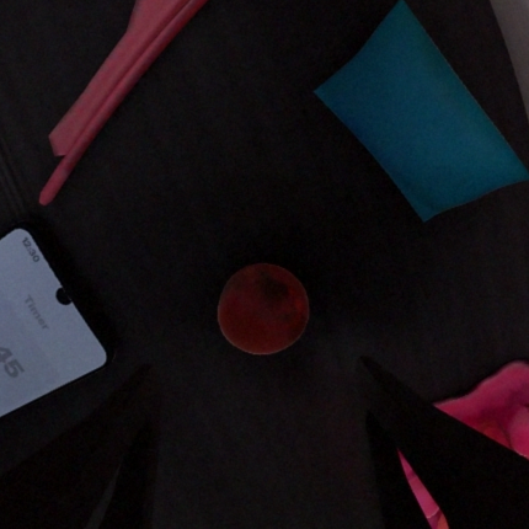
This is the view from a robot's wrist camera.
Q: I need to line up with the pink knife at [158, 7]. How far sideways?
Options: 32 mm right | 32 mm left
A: 32 mm left
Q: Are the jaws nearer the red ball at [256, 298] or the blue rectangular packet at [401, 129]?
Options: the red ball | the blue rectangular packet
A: the red ball
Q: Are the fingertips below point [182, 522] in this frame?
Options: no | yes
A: no
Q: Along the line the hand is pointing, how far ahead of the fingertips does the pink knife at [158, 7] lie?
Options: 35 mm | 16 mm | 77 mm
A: 77 mm
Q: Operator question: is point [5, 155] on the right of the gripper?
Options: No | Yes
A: No
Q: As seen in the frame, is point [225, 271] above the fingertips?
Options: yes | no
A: yes
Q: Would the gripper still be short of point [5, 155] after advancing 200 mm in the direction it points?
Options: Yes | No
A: No
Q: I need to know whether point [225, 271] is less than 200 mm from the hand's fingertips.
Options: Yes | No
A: Yes
